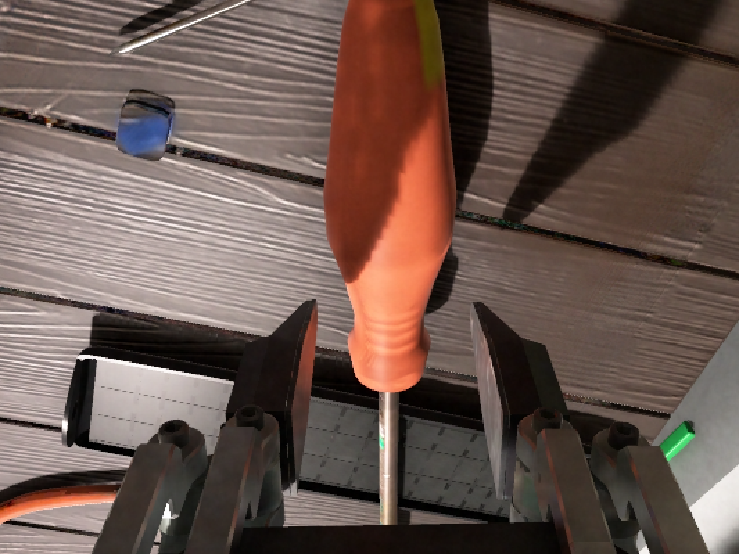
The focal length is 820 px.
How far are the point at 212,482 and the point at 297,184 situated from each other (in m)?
0.10

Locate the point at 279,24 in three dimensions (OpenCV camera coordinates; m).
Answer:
(-0.020, -0.056, 0.182)

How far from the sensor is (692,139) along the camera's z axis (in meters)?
0.20

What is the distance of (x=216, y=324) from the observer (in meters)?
0.24

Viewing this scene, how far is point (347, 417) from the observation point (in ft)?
0.82

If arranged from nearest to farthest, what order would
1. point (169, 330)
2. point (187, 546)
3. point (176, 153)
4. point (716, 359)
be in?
1. point (187, 546)
2. point (176, 153)
3. point (169, 330)
4. point (716, 359)

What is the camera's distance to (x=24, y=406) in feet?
0.85

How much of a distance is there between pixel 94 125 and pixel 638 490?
14.8 centimetres

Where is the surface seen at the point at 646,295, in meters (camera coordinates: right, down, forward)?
(0.079, 0.005, 0.229)

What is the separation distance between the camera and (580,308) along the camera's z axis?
23.3 centimetres

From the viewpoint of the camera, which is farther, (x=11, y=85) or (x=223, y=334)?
(x=223, y=334)

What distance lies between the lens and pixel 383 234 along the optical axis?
179 millimetres

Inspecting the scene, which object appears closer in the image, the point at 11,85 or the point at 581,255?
the point at 11,85

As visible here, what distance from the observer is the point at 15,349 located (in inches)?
9.63

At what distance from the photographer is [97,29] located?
183 millimetres

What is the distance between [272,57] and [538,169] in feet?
0.23

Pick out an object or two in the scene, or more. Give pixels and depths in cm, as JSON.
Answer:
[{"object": "long orange handled screwdriver", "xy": [405, 205], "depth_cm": 17.5}]

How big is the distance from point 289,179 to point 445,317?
0.06 m
